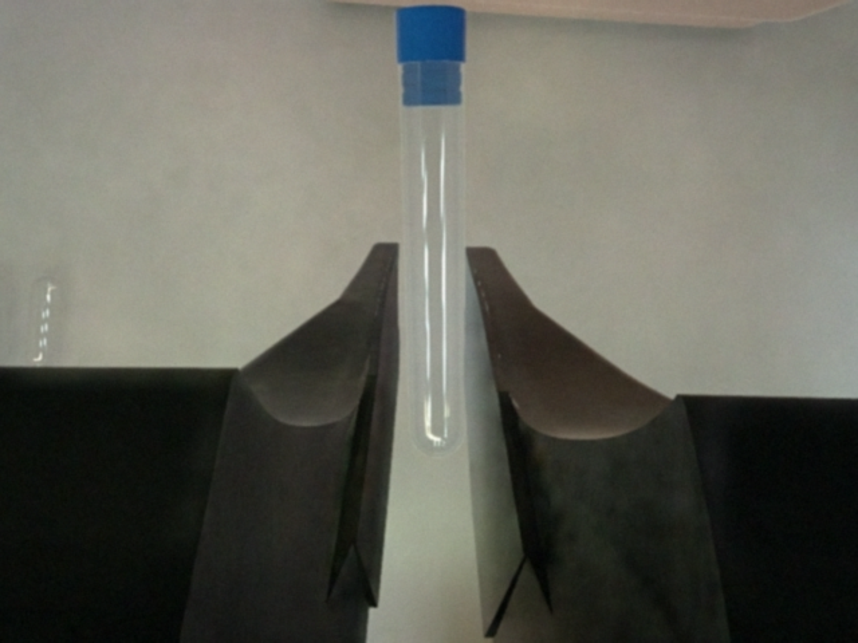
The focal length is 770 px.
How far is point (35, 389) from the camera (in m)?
0.034
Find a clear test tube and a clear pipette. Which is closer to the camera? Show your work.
Clear test tube: at (428, 153), depth: about 13.9 cm
Clear pipette: at (51, 290), depth: about 29.7 cm
Depths: 13.9 < 29.7
Closer: clear test tube
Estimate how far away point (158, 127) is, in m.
0.299
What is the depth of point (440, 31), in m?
0.134
